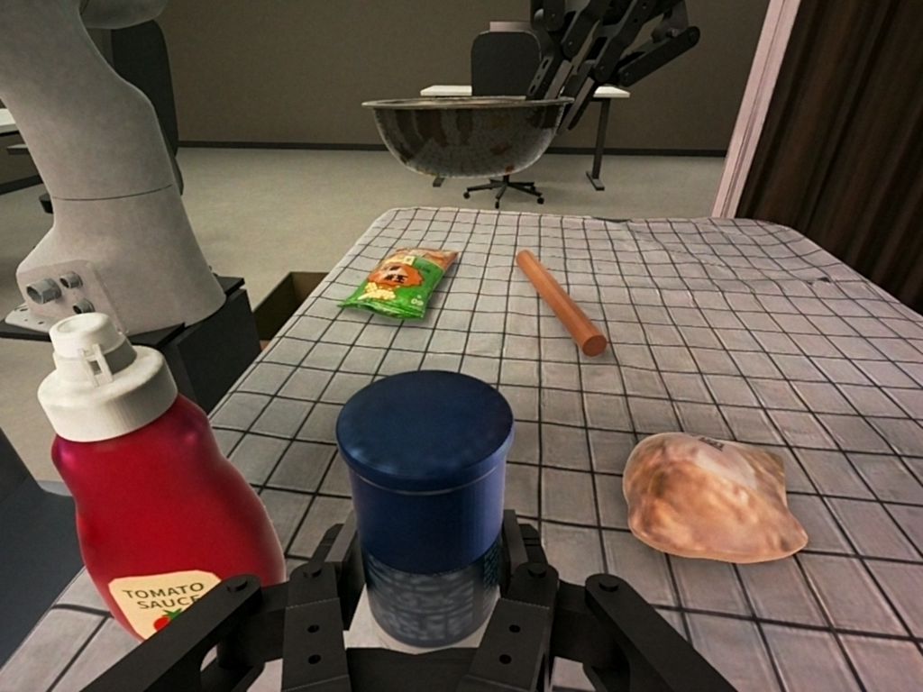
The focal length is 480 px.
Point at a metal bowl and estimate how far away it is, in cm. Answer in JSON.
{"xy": [493, 145], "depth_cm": 26.7}
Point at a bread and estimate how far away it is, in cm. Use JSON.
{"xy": [691, 477], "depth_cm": 28.5}
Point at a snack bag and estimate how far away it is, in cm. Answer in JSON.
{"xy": [400, 284], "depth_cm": 55.1}
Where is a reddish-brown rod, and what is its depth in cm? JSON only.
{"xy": [535, 272], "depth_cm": 59.5}
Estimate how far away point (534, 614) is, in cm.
10.7
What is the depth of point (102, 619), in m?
0.251
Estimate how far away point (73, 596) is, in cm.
26.1
